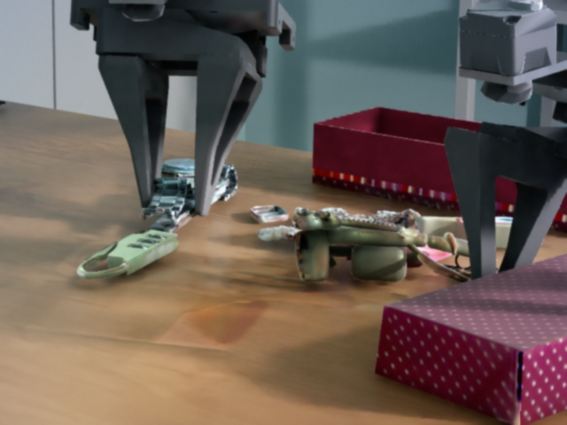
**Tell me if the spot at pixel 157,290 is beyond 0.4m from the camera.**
Yes

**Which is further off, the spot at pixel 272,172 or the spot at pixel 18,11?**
The spot at pixel 18,11

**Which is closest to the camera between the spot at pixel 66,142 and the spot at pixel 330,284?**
The spot at pixel 330,284

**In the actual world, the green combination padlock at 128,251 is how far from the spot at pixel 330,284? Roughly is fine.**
Around 0.09m

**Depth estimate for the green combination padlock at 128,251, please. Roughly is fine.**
Around 0.73m

